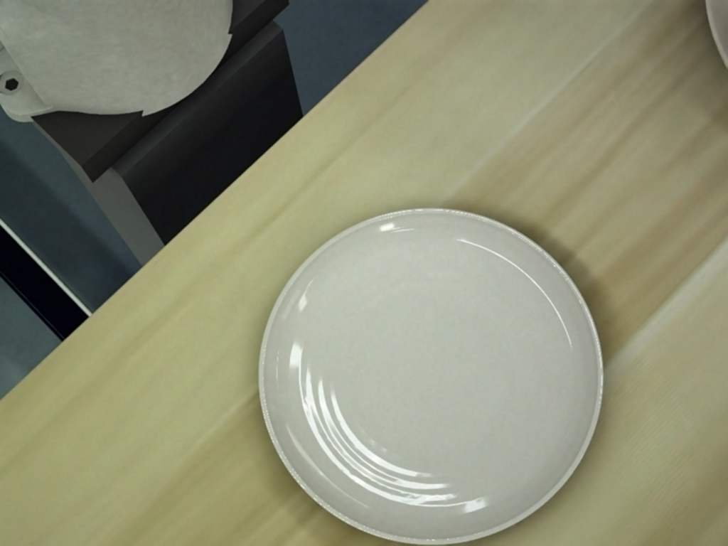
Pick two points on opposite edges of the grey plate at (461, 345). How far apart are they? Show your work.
Physical span: about 19.3 cm
Edge pixels: (258, 376), (603, 376)
Span in pixels = 603 - 258 = 345 px
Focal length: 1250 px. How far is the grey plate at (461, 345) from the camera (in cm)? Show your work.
Distance = focal length * physical span / span in pixels = 1250 * 19.3 / 345 = 69.9 cm
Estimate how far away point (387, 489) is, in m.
0.696
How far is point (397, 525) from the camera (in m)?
0.682
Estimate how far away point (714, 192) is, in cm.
74.9
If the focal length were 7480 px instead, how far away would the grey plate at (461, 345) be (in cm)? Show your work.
Distance = focal length * physical span / span in pixels = 7480 * 19.3 / 345 = 418.4 cm
